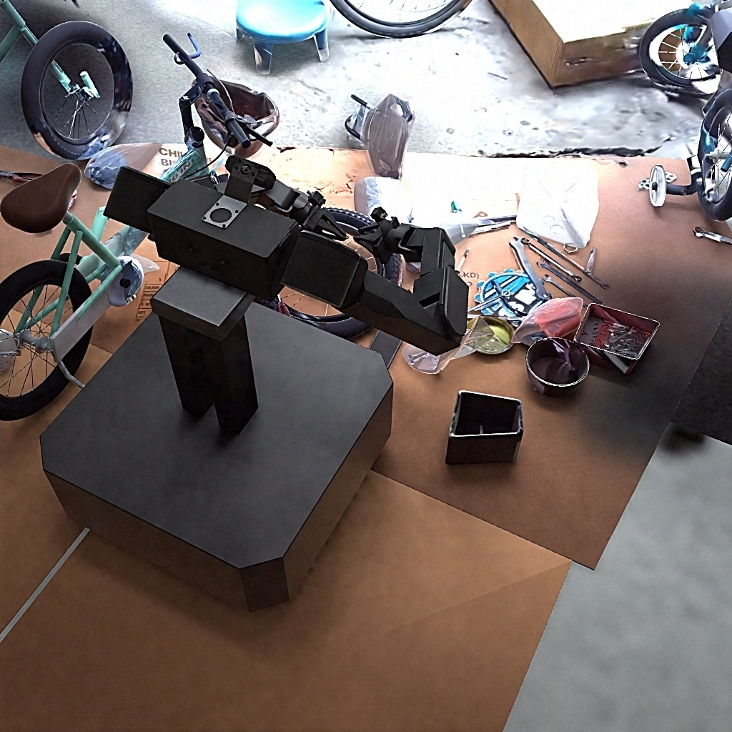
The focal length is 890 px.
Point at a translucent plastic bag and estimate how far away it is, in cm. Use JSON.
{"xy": [570, 218], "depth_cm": 259.9}
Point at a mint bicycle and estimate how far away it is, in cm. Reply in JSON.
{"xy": [33, 120], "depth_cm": 261.6}
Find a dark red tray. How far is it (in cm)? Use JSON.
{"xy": [605, 312], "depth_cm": 239.8}
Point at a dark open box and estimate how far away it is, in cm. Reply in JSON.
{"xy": [460, 449], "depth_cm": 211.1}
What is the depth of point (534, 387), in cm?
229.6
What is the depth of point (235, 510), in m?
1.795
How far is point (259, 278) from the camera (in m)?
1.622
